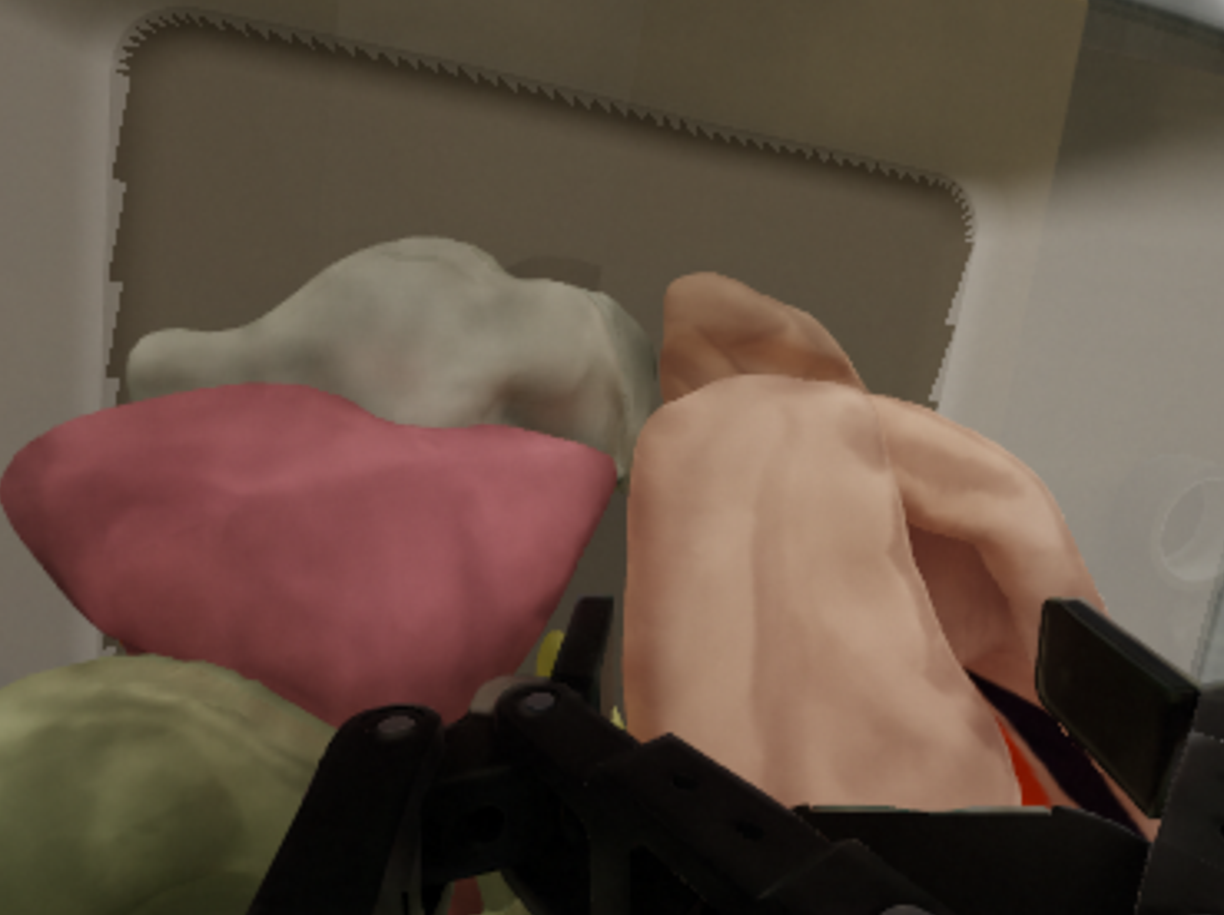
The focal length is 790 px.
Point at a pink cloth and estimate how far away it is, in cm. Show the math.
Position in the image: (485, 528)
Endpoints: (267, 685), (325, 391)
Apparent size = √((325 − 267)² + (685 − 391)²) = 300 px
True size ≈ 5.3 cm
Distance = focal length × true size / apparent size = 790 × 5.3 / 300 = 14.0 cm
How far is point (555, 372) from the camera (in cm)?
17.1
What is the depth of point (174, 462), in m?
0.131
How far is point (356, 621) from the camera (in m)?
0.135
